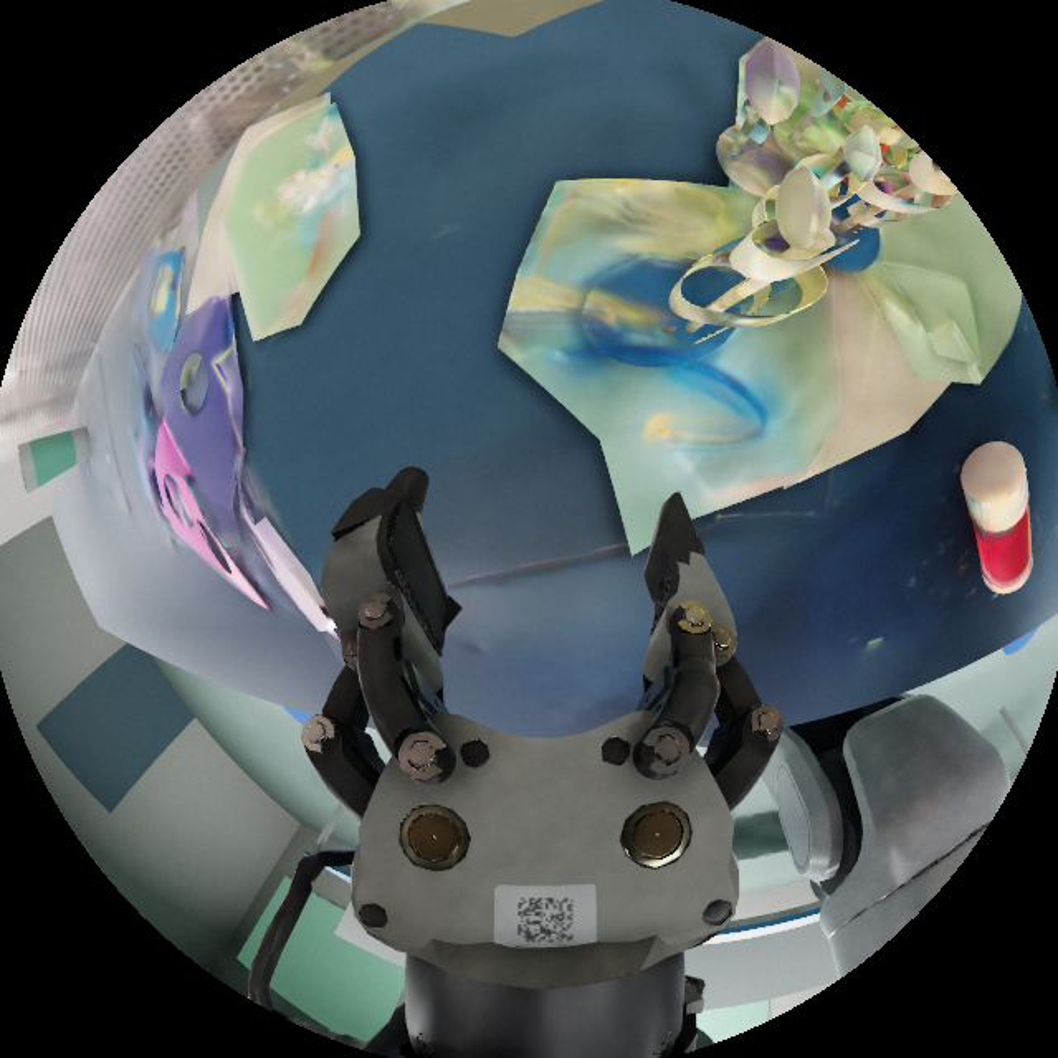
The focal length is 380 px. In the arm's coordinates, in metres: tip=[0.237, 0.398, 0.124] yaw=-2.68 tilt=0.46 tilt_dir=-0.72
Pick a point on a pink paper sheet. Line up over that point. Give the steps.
Pink paper sheet: pixel (166, 452)
Spot straight below the gripper: (566, 465)
Error right in the image ~ -0.378 m
Error up in the image ~ 0.034 m
Image right, in the arm's axes = (cos(yaw), sin(yaw)) = (cos(-2.68), sin(-2.68)) = (-0.895, -0.445)
Image up, in the arm's axes = (-sin(yaw), cos(yaw)) = (0.445, -0.895)
Move = error right * image right + error up * image up = -0.378 * (-0.895, -0.445) + 0.034 * (0.445, -0.895) = (0.353, 0.138) m
Goal = tip + move = (0.237, 0.398) + (0.353, 0.138) = (0.590, 0.536) m
Distance to move = sqrt(0.353**2 + 0.138**2) = 0.379 m
Lined up to begin with (within 0.02 m)? 0.379 >= 0.02, so no
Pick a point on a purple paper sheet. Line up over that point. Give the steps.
Purple paper sheet: pixel (197, 437)
Spot straight below the gripper: (566, 465)
Error right in the image ~ -0.304 m
Error up in the image ~ 0.038 m
Image right, in the arm's axes = (cos(yaw), sin(yaw)) = (cos(-2.68), sin(-2.68)) = (-0.895, -0.445)
Image up, in the arm's axes = (-sin(yaw), cos(yaw)) = (0.445, -0.895)
Move = error right * image right + error up * image up = -0.304 * (-0.895, -0.445) + 0.038 * (0.445, -0.895) = (0.289, 0.101) m
Goal = tip + move = (0.237, 0.398) + (0.289, 0.101) = (0.526, 0.499) m
Distance to move = sqrt(0.289**2 + 0.101**2) = 0.306 m
Lined up to begin with (within 0.02 m)? 0.306 >= 0.02, so no
